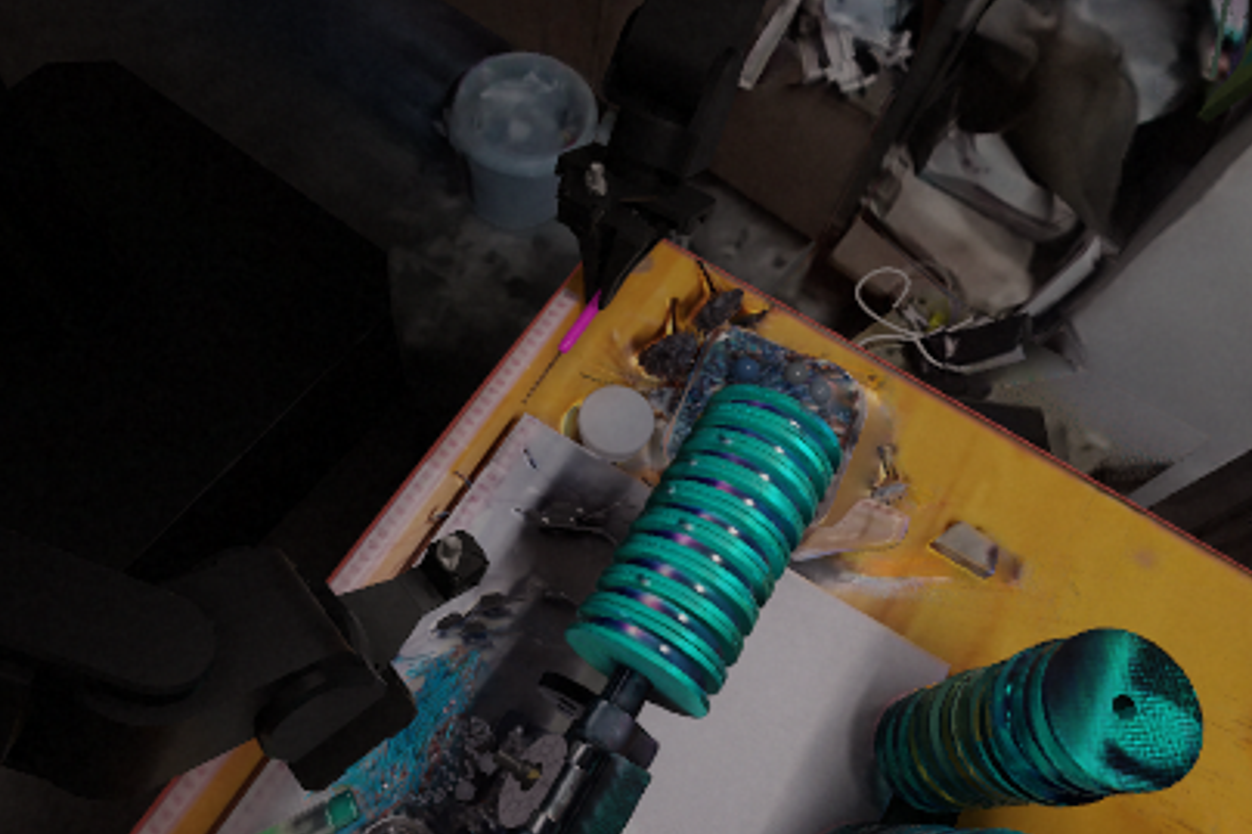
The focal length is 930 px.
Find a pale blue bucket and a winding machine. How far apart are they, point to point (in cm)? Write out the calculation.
Pale blue bucket: pixel (537, 119), depth ≈ 144.0 cm
Winding machine: pixel (646, 637), depth ≈ 40.7 cm
Difference across the image ≈ 64.5 cm
Depth difference = 144.0 - 40.7 = 103.3 cm
Total distance = √(difference across the image² + depth difference²) = √(64.5² + 103.3²) = 121.8 cm
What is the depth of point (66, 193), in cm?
97.6
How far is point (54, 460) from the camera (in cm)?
104.2
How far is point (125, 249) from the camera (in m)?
1.152
